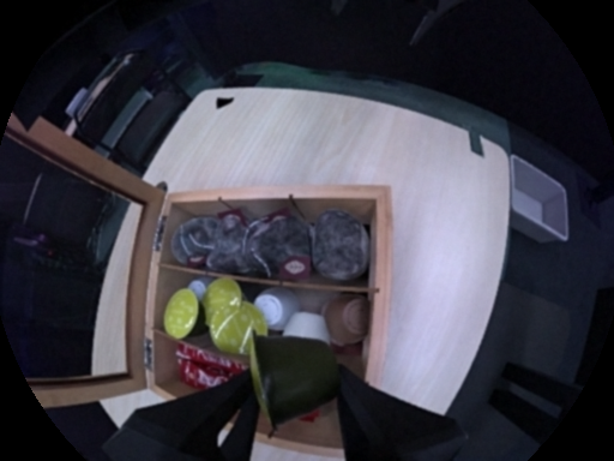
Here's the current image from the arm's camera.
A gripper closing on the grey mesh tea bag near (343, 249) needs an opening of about 5 cm.
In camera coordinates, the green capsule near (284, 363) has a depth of 8 cm.
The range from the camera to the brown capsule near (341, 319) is 16 cm.
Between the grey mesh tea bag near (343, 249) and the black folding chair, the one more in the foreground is the grey mesh tea bag.
